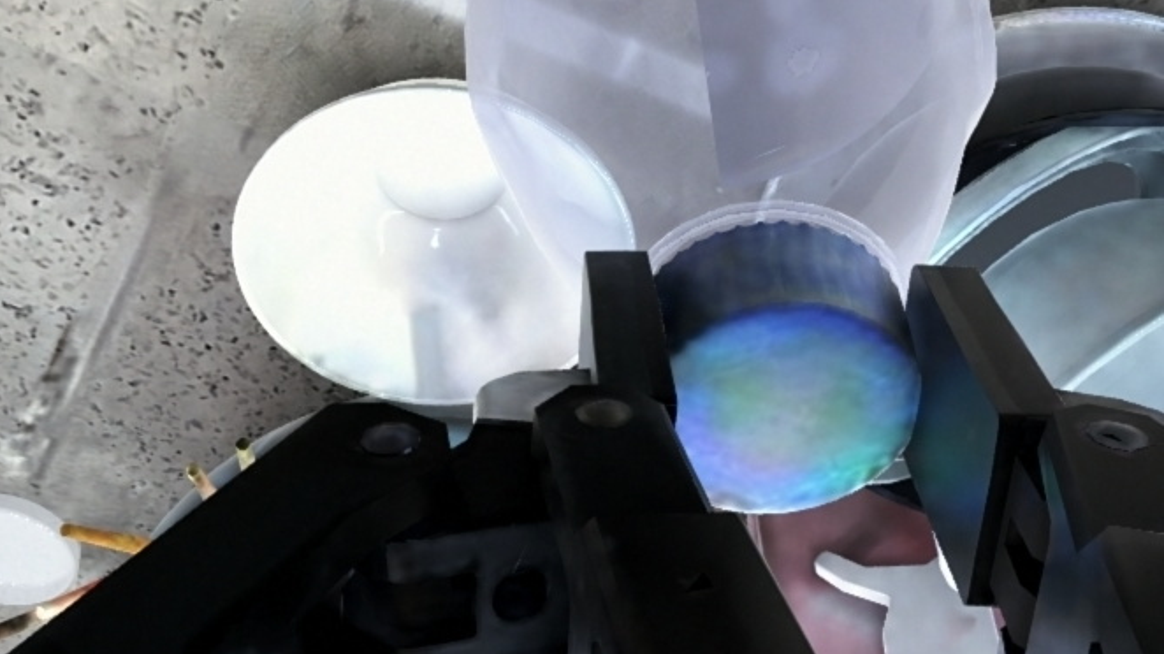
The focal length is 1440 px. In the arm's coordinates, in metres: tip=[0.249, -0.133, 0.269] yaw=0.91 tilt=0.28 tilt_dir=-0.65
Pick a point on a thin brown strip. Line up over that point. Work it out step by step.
Thin brown strip: at (25, 624)
Going straight down, the gripper lands: above the image
Offset right in the image ~ -0.175 m
Offset up in the image ~ -0.252 m
Image right, in the arm's axes = (cos(yaw), sin(yaw)) = (cos(0.91), sin(0.91)) = (0.614, 0.790)
Image up, in the arm's axes = (-sin(yaw), cos(yaw)) = (-0.790, 0.614)
Move = offset right * image right + offset up * image up = -0.175 * (0.614, 0.790) + (-0.252) * (-0.790, 0.614) = (0.092, -0.293) m
Goal = tip + move = (0.249, -0.133) + (0.092, -0.293) = (0.341, -0.426) m
Length of the move = sqrt(0.092**2 + (-0.293)**2) = 0.307 m
Lined up already (within 0.02 m)? 0.307 >= 0.02, so no
